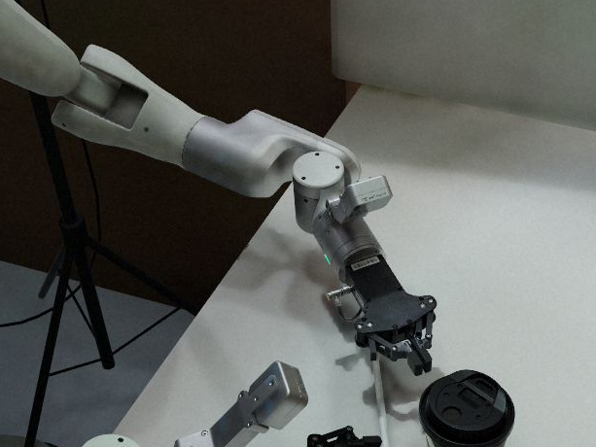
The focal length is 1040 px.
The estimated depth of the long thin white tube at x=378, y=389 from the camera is 1.11 m.
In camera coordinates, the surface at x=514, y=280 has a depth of 1.23 m.
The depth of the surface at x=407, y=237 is 1.30 m.
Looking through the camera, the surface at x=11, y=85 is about 1.93 m away.
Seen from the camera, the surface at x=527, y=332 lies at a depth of 1.17 m.
